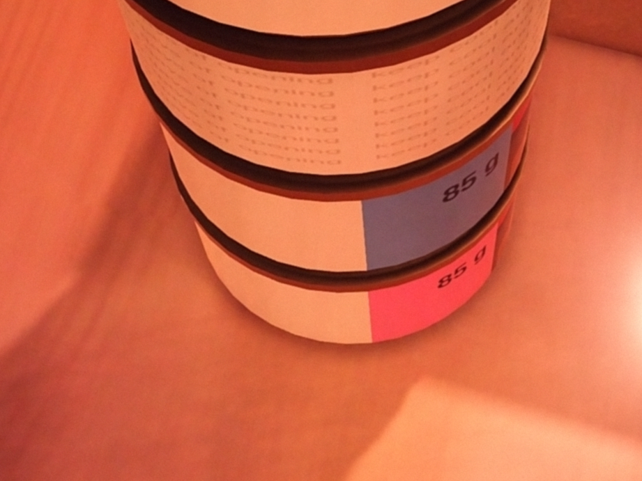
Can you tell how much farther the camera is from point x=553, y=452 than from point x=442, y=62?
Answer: Taking point x=442, y=62 as the reference, point x=553, y=452 is farther away by 6.8 centimeters.
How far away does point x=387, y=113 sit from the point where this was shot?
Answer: Point x=387, y=113 has a depth from the camera of 15.3 centimeters.
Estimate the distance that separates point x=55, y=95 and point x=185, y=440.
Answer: The distance of point x=55, y=95 from point x=185, y=440 is about 8.9 centimeters.
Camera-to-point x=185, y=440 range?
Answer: The z-distance from the camera to point x=185, y=440 is 22.2 centimeters.
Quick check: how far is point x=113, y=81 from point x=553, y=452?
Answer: The distance separating point x=113, y=81 and point x=553, y=452 is roughly 12.9 centimeters.
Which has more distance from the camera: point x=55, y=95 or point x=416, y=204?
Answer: Of the two, point x=416, y=204 and point x=55, y=95, the farther is point x=55, y=95.
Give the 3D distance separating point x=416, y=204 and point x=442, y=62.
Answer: The actual distance between point x=416, y=204 and point x=442, y=62 is close to 3.5 centimeters.
